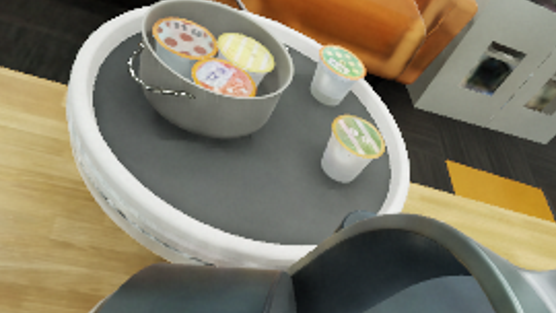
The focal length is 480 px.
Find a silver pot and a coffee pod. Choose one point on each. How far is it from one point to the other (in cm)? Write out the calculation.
Silver pot: pixel (171, 93), depth ~ 34.8 cm
Coffee pod: pixel (334, 87), depth ~ 47.7 cm
Offset across the image ~ 12.1 cm
Depth offset = 47.7 - 34.8 = 12.9 cm
Total distance = sqrt(offset across the image**2 + depth offset**2) = sqrt(12.1**2 + 12.9**2) = 17.7 cm
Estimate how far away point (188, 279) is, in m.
0.113
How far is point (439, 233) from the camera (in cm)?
10.4
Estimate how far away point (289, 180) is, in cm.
41.0
